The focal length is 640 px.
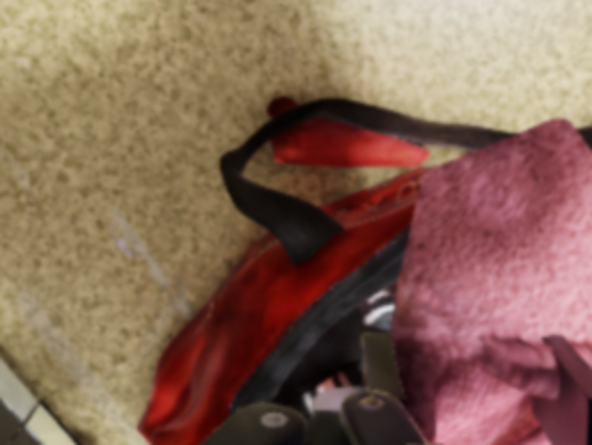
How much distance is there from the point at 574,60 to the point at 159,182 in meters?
0.296

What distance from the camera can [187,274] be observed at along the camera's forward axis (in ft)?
1.595

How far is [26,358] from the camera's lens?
0.519 metres

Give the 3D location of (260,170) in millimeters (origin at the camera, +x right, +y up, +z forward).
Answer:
(-25, 37, 456)

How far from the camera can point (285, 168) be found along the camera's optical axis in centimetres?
45.4

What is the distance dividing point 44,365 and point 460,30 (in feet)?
1.327

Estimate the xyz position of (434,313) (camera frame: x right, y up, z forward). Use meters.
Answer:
(0.034, -0.022, 0.155)

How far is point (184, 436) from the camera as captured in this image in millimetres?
345

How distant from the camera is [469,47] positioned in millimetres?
420

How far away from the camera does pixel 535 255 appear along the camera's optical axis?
6.34 inches

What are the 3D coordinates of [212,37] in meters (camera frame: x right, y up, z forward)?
(-0.055, 0.123, 0.428)

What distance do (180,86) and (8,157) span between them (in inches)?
5.41

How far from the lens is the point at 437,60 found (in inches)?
16.68

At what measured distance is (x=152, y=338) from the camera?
1.660 feet

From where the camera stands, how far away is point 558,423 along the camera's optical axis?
0.472 ft
